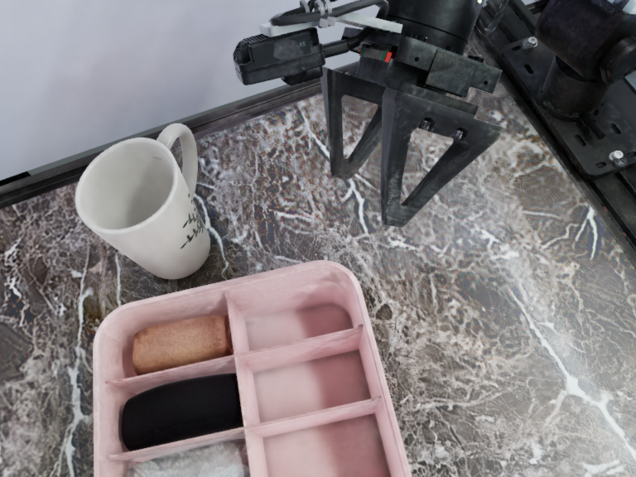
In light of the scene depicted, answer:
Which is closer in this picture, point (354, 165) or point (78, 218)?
point (354, 165)

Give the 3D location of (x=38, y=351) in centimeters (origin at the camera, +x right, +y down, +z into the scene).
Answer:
(-29.1, 11.8, 54.1)

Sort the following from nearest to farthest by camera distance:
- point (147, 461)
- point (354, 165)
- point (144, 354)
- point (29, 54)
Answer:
point (354, 165)
point (147, 461)
point (144, 354)
point (29, 54)

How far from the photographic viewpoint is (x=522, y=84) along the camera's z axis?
616 mm

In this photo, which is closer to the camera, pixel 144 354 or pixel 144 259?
pixel 144 354

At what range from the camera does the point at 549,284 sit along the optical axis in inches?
20.50

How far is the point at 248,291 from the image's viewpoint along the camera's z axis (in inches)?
18.88

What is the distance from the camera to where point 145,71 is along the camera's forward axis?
631mm

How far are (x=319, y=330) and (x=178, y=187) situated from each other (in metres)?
0.193

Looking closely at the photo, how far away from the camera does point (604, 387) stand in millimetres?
474

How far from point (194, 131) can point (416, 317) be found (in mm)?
391

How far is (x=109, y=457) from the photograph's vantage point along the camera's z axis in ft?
1.360

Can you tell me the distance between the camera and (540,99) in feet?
1.939

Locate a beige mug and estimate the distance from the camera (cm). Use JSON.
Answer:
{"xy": [136, 192], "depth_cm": 52.6}

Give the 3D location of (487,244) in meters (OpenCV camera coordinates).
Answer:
(0.173, 0.006, 0.546)

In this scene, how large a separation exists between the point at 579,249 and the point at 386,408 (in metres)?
0.272

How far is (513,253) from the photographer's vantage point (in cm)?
53.9

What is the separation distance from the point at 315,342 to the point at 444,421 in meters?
0.137
